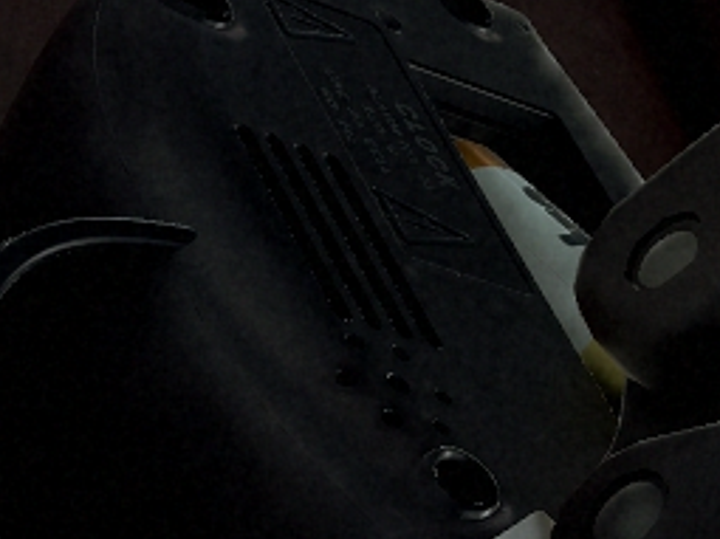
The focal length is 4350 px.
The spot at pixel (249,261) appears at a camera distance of 12.5 inches.
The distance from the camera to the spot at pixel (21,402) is 12.9 inches.
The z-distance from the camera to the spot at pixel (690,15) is 22.8 inches.
